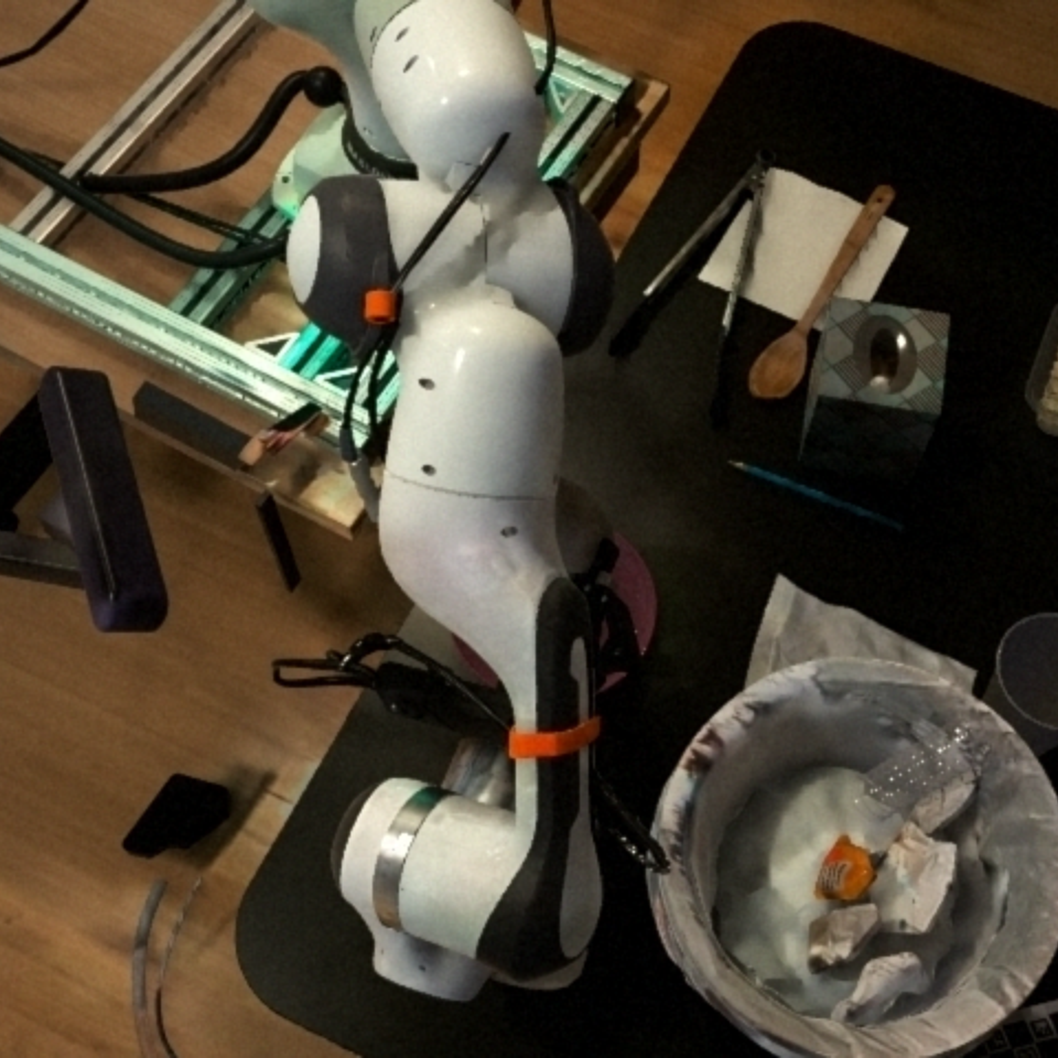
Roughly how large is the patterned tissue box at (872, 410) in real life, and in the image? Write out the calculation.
Actual span: about 16.6 cm
Edges: (862, 475), (890, 304)
Span in pixels = sqrt((890 - 862)^2 + (475 - 304)^2) = 173 px
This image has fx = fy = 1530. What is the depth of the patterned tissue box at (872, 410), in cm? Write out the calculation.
Distance = focal length * actual span / span in pixels = 1530 * 16.6 / 173 = 146.8 cm
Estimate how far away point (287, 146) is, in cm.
155.0
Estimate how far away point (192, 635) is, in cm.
210.7
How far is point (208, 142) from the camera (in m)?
1.548
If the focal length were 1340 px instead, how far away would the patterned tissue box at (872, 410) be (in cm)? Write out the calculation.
Distance = focal length * actual span / span in pixels = 1340 * 16.6 / 173 = 128.6 cm
